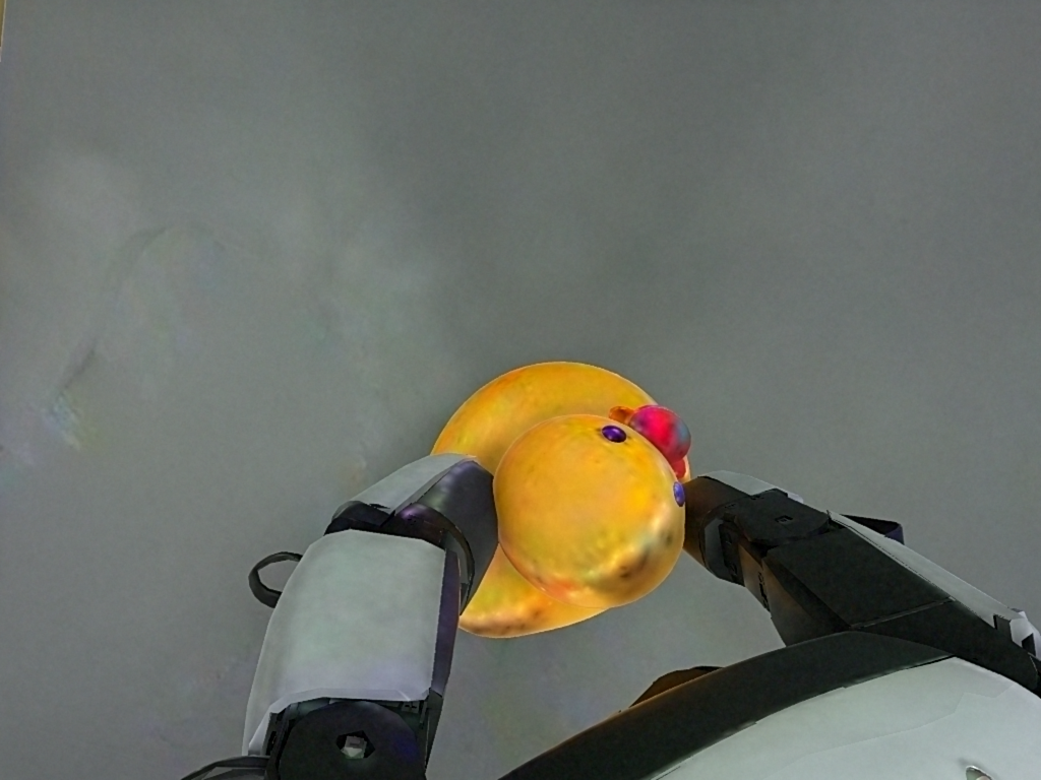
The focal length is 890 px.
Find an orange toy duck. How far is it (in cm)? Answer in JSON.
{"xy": [552, 495], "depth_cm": 17.9}
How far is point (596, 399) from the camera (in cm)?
21.4
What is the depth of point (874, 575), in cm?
14.3
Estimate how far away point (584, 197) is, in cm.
26.6
